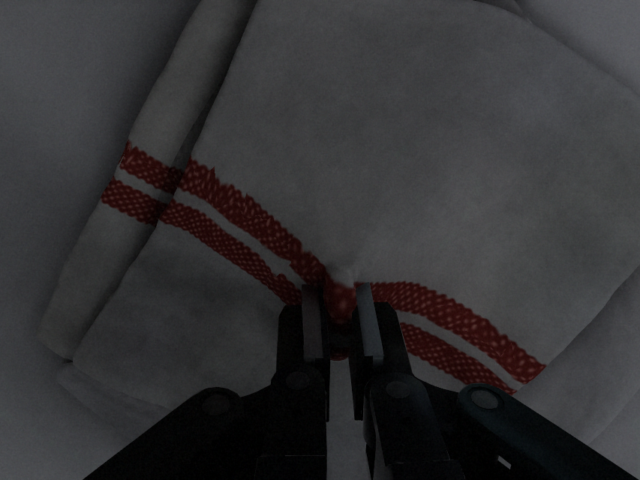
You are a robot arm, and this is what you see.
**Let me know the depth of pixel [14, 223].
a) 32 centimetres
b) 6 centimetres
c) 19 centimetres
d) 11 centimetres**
c

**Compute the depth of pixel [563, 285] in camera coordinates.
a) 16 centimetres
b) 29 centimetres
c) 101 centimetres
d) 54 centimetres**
a

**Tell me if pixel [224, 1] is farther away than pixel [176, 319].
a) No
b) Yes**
a

